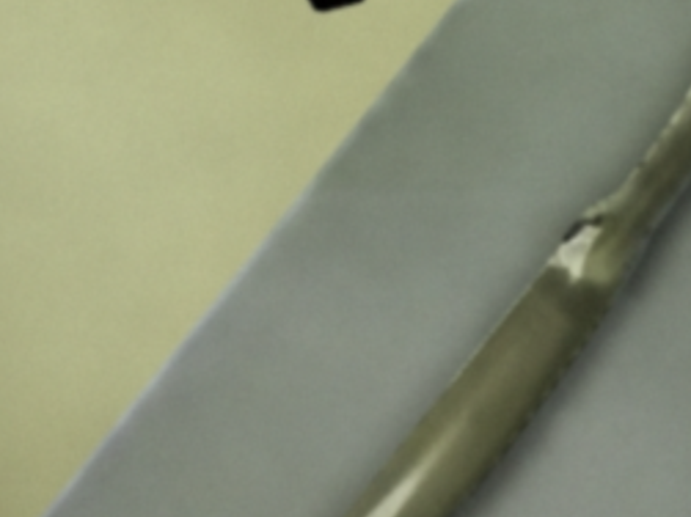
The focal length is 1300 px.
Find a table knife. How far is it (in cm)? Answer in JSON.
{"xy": [463, 416], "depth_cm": 26.9}
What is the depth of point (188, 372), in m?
0.272
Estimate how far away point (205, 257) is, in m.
1.306
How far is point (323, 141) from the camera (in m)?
1.402
